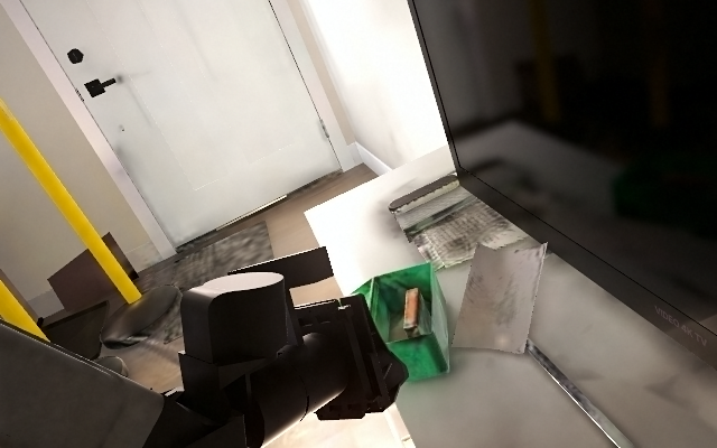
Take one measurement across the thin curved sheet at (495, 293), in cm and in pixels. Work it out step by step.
Physical size ≈ 8.8 cm
Endpoints: (466, 287), (534, 301)
Size in the image = √((534 − 466)² + (301 − 287)²) = 69 px
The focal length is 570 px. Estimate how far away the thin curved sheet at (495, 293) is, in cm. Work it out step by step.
Depth = focal length × physical size / size in the image = 570 × 8.8 / 69 = 72.7 cm
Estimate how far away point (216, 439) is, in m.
0.352
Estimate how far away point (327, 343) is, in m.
0.470
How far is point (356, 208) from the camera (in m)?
1.116
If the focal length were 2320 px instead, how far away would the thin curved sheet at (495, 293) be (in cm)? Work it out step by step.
Depth = focal length × physical size / size in the image = 2320 × 8.8 / 69 = 295.9 cm
